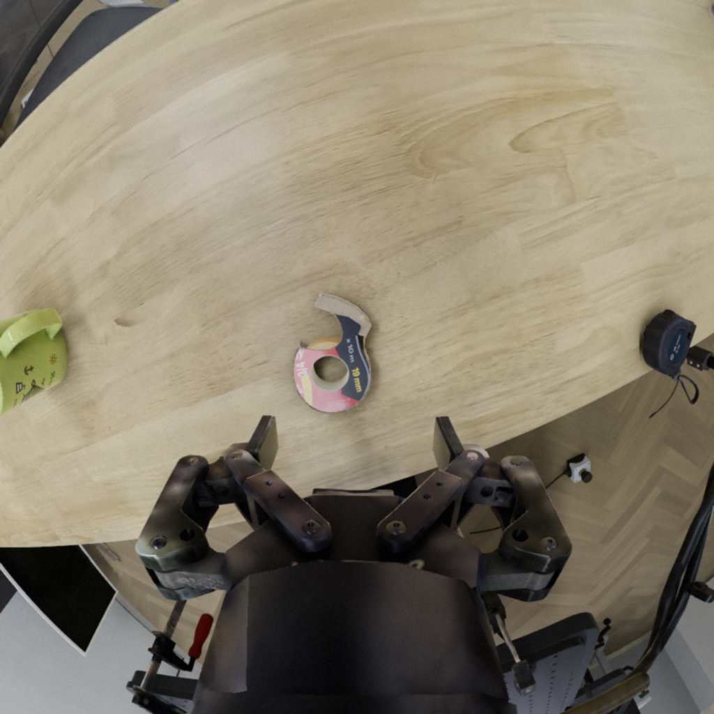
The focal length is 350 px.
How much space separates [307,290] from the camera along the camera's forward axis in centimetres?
26.6

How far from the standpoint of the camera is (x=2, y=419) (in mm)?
305

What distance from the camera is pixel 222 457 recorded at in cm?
14.9

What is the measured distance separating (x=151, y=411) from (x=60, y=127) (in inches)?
12.20

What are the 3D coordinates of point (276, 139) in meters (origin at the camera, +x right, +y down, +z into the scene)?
(-0.061, -0.166, 0.231)

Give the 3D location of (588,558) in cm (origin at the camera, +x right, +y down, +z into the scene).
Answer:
(115.1, 99.9, 129.7)

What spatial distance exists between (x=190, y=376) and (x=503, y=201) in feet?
0.982

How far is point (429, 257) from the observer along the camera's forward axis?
25.9 cm

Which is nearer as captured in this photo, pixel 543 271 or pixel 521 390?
pixel 543 271

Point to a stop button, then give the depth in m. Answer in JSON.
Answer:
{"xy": [576, 473], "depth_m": 1.059}

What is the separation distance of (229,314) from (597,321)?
0.324m

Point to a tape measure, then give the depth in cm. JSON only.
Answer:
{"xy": [666, 329], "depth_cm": 24.0}

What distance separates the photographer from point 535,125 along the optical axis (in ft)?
0.735

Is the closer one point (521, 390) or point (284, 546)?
point (284, 546)

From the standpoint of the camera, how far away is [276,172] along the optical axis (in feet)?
0.784

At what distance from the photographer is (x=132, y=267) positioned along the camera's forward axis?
0.844 feet

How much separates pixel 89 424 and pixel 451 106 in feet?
1.507

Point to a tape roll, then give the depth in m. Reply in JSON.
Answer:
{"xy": [344, 399], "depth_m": 0.273}

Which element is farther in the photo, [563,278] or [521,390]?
[521,390]

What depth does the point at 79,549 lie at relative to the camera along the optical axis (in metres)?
1.132
